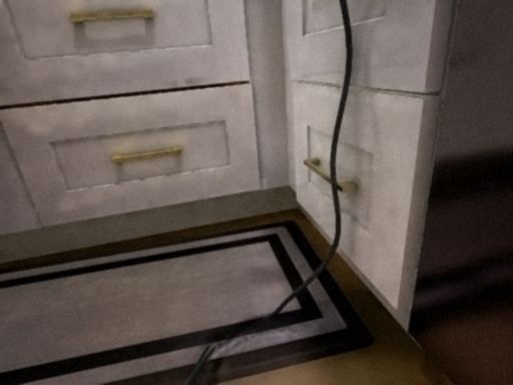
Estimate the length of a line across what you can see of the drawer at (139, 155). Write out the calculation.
True span ≈ 52.3 cm
Opposite edges: (20, 168), (256, 143)
Span in pixels = √((256 − 20)² + (168 − 143)²) = 237 px
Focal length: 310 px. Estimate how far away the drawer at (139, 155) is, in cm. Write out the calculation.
Distance = focal length × true span / span in pixels = 310 × 52.3 / 237 = 68.4 cm
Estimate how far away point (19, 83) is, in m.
0.61
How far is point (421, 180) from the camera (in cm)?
33.7
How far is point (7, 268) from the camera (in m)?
0.78
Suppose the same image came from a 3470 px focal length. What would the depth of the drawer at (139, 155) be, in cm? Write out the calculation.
Distance = focal length × true span / span in pixels = 3470 × 52.3 / 237 = 765.7 cm
